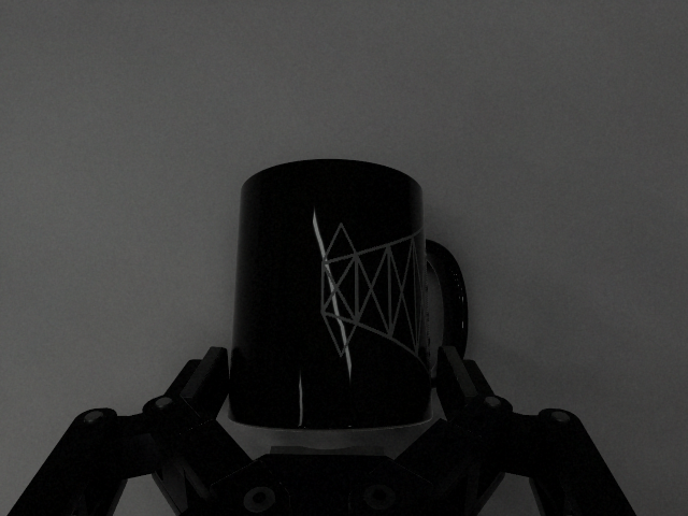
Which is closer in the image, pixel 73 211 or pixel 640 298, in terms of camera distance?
pixel 73 211

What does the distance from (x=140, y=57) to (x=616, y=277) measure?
0.995 feet

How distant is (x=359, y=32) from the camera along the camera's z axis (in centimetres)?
28.1

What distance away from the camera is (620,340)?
259mm

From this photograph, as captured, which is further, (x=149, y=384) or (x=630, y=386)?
(x=630, y=386)

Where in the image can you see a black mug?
(313, 323)

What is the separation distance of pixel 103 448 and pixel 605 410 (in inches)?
9.66

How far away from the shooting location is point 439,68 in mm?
283

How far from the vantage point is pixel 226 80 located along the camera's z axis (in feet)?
0.854

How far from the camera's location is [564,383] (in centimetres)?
24.8

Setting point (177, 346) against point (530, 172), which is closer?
point (177, 346)

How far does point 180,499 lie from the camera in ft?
0.404

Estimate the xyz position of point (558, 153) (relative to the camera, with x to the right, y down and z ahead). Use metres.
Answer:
(0.133, -0.065, 0.282)

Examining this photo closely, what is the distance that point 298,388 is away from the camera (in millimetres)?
151

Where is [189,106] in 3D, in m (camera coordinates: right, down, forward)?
(-0.086, -0.084, 0.253)

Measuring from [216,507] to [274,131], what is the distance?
0.667ft

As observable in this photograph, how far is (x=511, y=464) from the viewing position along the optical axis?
5.35 inches

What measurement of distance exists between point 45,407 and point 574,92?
1.141 ft
